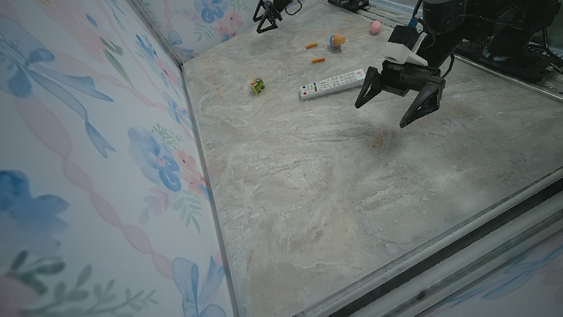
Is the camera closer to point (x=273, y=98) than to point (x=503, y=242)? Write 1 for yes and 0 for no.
0

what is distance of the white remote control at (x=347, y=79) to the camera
around 570 mm

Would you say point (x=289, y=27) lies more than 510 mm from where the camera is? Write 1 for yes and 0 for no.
1

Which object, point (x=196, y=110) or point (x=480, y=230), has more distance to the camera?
point (x=196, y=110)

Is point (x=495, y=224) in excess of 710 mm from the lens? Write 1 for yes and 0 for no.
0

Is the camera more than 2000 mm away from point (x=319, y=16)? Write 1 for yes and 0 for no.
0

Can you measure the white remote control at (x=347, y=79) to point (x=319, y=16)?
around 494 mm

